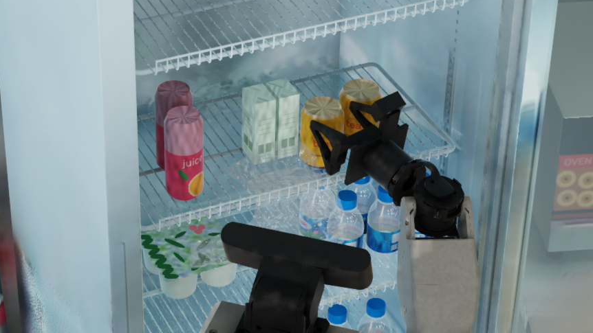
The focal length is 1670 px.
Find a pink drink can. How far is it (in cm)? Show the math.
Pixel: (185, 154)
Edge pixels: (183, 105), (185, 200)
Size in the image = √((185 − 183)² + (200 − 105)²) = 95 px
Physical size ≈ 13.5 cm
Depth = focal length × physical size / size in the image = 1670 × 13.5 / 95 = 237.3 cm
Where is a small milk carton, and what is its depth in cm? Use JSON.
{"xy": [259, 113], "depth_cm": 236.2}
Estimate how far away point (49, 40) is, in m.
2.253
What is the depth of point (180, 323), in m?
2.974
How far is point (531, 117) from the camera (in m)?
2.298
